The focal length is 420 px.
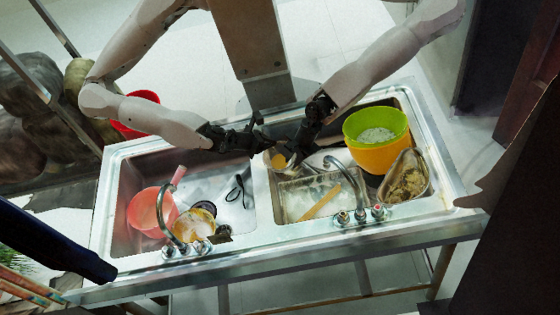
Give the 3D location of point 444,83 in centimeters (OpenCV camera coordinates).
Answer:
(88.2, -40.1, 227.6)

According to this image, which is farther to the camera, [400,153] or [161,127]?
[400,153]

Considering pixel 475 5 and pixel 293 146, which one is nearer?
pixel 293 146

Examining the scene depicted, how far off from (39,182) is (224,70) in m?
1.353

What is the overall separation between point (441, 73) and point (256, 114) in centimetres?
140.6

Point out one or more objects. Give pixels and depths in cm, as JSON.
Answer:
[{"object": "lime green plastic bowl", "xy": [385, 124], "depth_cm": 150.9}, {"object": "orange plastic bowl", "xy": [367, 157], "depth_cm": 137.4}, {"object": "steel tap", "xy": [363, 218], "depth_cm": 123.6}, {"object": "metal container", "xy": [413, 155], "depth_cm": 136.2}]

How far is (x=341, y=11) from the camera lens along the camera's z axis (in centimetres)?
295.2

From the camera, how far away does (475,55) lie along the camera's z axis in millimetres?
1934

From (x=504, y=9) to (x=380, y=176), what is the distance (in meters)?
0.919

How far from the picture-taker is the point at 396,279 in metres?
1.901

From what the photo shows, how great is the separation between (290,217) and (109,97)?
729mm

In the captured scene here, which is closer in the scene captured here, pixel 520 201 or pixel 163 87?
pixel 520 201

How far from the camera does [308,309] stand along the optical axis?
1.897 metres

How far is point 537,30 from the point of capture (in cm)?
158.3

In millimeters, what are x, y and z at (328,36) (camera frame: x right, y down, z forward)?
(327, -825, 2835)

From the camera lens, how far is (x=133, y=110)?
1265mm

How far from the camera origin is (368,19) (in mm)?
2850

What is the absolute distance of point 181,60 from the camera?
299.2 cm
